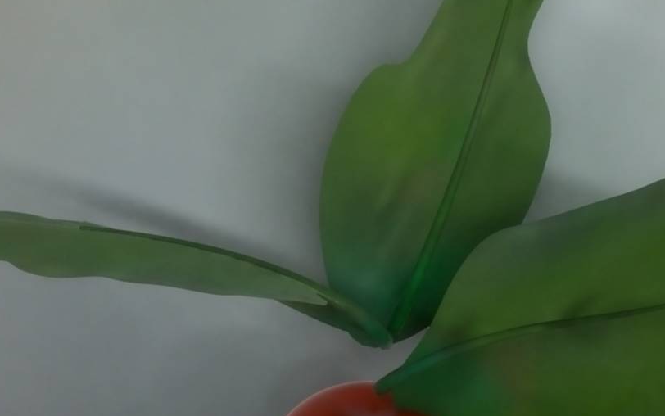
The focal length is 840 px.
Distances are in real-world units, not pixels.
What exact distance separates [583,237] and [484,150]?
1.31 inches

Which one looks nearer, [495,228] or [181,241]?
[181,241]

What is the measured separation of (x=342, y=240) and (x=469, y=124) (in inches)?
1.28

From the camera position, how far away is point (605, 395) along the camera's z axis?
147mm

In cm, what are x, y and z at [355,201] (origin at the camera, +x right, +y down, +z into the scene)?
(0.4, -0.1, 15.6)

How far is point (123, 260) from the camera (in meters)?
0.11

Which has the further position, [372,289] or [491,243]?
[372,289]

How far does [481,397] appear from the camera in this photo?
15.3 cm

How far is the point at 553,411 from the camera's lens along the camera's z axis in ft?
0.49

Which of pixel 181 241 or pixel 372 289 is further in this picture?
pixel 372 289

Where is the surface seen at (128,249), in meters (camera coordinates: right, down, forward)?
(-0.027, 0.006, 0.113)

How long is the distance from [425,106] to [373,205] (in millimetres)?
21

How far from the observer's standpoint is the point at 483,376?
5.98 inches

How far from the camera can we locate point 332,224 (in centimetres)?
15.6

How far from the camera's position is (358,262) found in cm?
15.9

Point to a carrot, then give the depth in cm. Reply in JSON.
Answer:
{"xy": [418, 162], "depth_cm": 15.7}

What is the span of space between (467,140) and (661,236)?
0.04m

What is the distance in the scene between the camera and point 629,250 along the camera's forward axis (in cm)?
13.0
